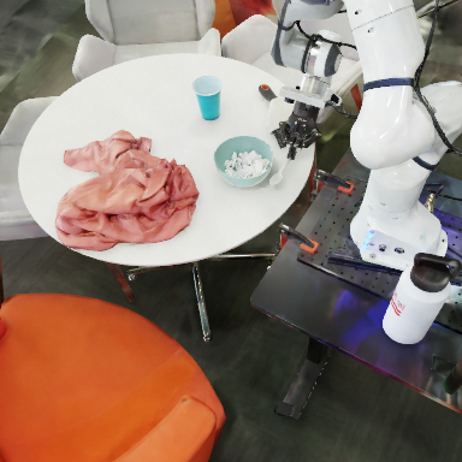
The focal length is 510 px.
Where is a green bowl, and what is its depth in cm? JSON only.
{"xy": [248, 141], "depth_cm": 151.1}
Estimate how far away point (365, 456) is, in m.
1.733
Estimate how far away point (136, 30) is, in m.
2.359
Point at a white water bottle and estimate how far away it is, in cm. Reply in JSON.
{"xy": [402, 325], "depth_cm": 102.8}
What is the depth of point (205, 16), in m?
2.271
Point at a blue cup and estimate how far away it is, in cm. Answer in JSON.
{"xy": [208, 108], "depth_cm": 159.5}
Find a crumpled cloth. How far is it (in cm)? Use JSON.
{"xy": [107, 207], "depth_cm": 133.2}
